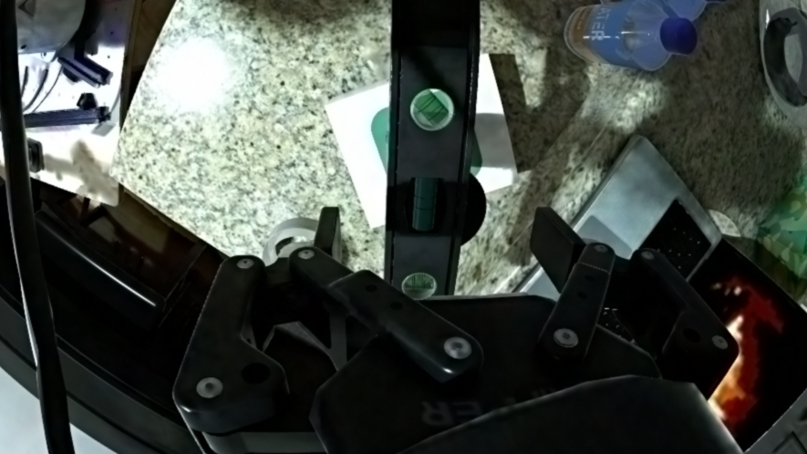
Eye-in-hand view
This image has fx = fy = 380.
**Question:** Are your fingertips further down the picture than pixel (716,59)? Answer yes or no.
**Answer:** yes

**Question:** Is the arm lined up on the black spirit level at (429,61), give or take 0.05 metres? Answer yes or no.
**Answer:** no

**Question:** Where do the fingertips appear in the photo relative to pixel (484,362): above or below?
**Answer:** above

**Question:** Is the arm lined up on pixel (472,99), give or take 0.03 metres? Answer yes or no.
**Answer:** no

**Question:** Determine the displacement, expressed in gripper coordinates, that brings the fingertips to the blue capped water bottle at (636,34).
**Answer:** 0.196 metres to the right, 0.108 metres up, 0.123 metres forward

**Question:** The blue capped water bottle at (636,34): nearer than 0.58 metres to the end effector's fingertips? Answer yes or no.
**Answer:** yes

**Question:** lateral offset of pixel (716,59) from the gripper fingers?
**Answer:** 0.336 metres to the right

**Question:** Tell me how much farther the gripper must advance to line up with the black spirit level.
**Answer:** about 0.009 metres

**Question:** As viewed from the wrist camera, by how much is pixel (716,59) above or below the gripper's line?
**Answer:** 0.108 metres up

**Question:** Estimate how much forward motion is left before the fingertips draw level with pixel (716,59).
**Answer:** about 0.139 metres

